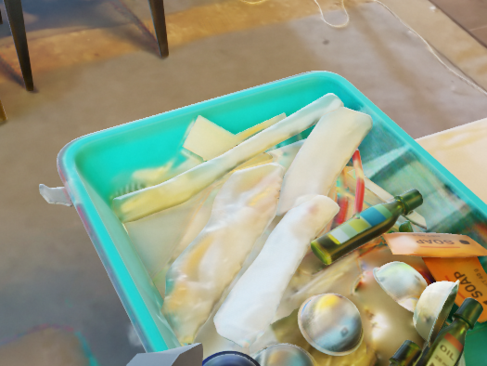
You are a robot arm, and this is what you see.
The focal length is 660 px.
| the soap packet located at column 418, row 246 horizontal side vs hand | Right |
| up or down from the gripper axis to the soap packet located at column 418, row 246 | Down |
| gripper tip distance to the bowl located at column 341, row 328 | 30.0 centimeters |
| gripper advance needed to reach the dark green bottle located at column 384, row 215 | 37.1 centimeters |
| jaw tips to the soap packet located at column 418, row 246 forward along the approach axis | 35.2 centimeters |
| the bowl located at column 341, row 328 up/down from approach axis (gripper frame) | Down: 7.5 centimeters |
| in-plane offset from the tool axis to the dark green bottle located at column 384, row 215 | Right: 3.8 centimeters / up: 0.6 centimeters |
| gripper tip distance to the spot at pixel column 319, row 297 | 31.5 centimeters |
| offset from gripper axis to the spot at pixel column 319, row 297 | Left: 2.0 centimeters / down: 5.5 centimeters |
